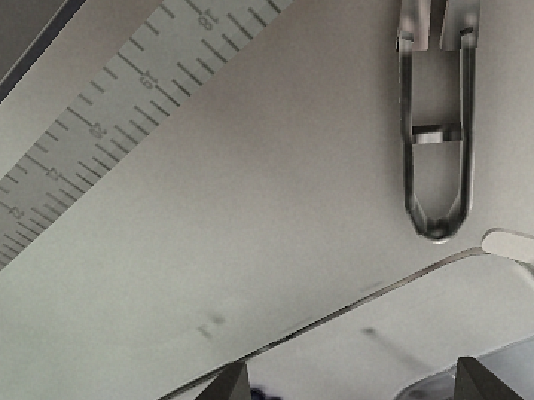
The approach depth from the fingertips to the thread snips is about 57 millimeters.
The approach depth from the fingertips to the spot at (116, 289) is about 96 millimeters.
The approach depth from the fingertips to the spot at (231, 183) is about 79 millimeters.
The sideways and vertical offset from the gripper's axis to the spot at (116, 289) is 86 millimeters left and 42 millimeters down.
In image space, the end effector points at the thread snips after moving up.
